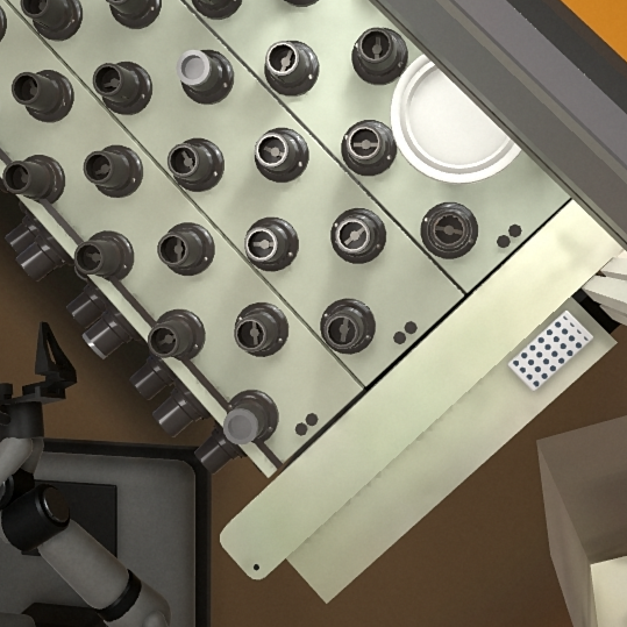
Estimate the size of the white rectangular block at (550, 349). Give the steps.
True size: about 8.2 cm
Edges: (520, 378), (580, 323)
Size in pixels = sqrt((580 - 520)^2 + (378 - 323)^2) = 81 px
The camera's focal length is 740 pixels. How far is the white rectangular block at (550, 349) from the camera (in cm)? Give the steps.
Depth = focal length * true size / size in pixels = 740 * 8.2 / 81 = 74.9 cm
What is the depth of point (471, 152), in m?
0.633
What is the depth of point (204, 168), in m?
0.790
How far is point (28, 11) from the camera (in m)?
0.812
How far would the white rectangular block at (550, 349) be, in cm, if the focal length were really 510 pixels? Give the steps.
Depth = focal length * true size / size in pixels = 510 * 8.2 / 81 = 51.6 cm
